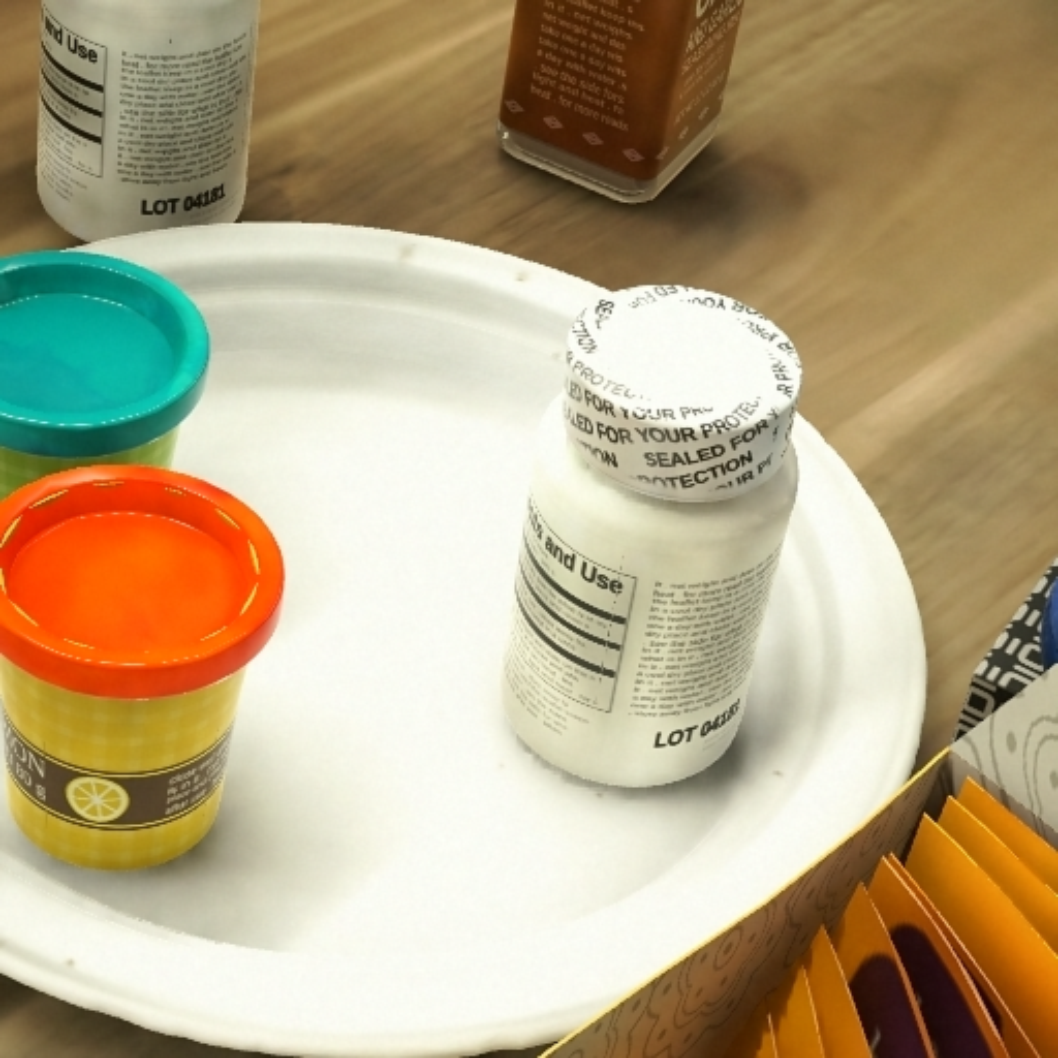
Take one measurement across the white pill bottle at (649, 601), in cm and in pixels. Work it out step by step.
True size ~ 4.5 cm
Edges: (514, 575), (764, 624)
Size in the image = sqrt((764 - 514)**2 + (624 - 575)**2) = 255 px
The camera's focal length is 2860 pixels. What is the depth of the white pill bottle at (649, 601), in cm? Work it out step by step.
Distance = focal length * true size / size in the image = 2860 * 4.5 / 255 = 50.5 cm
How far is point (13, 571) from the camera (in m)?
0.469
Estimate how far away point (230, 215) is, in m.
0.628
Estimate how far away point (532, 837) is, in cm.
50.7
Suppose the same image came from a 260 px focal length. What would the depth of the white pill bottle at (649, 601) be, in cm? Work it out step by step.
Distance = focal length * true size / size in the image = 260 * 4.5 / 255 = 4.6 cm
